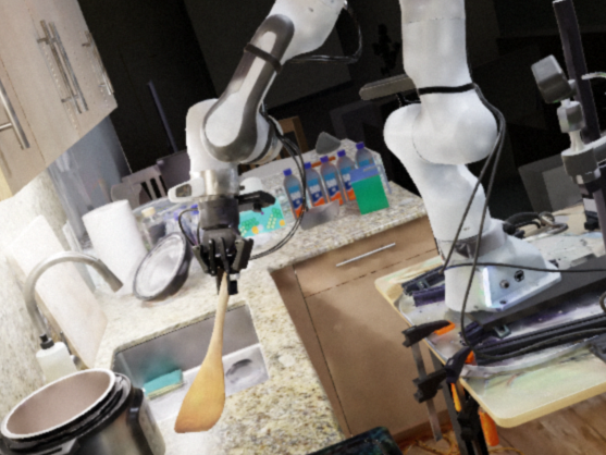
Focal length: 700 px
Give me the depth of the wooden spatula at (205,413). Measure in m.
roughly 1.21 m
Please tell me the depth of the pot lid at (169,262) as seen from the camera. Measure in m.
roughly 2.20 m
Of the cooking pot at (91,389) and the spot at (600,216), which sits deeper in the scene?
the cooking pot at (91,389)
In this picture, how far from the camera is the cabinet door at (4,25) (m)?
roughly 1.21 m
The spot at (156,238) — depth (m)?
roughly 2.43 m
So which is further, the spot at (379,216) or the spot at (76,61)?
the spot at (379,216)
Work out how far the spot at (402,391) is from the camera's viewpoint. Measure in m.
roughly 2.39 m
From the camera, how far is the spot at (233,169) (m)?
roughly 1.28 m
